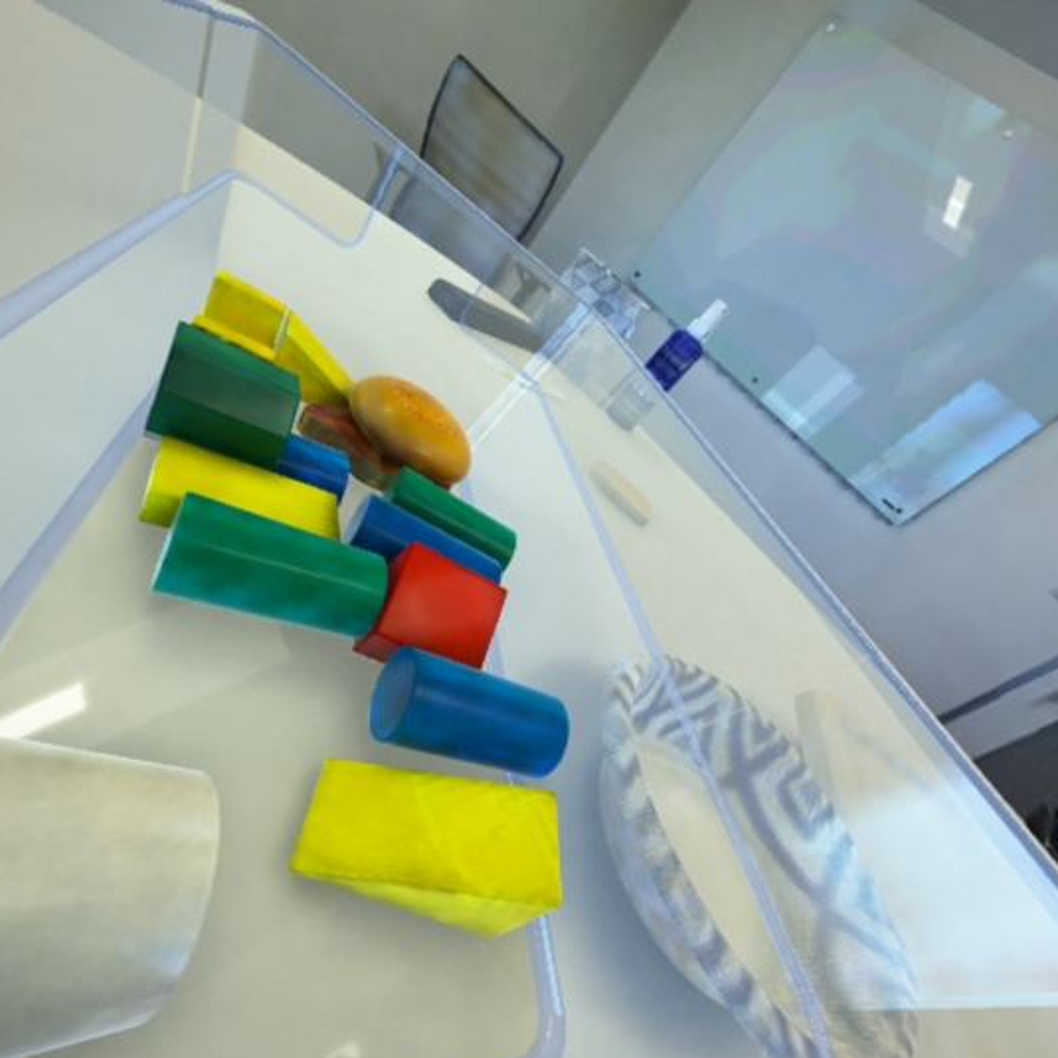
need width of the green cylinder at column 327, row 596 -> approximately 27 millimeters
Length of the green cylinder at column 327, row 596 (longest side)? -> approximately 59 millimeters
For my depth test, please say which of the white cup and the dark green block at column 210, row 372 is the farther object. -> the dark green block
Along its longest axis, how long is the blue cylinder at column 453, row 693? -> approximately 64 millimeters
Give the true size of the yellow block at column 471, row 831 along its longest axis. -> approximately 65 millimeters
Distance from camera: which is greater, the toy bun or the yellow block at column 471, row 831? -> the toy bun
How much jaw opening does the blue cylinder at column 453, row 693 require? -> approximately 28 millimeters
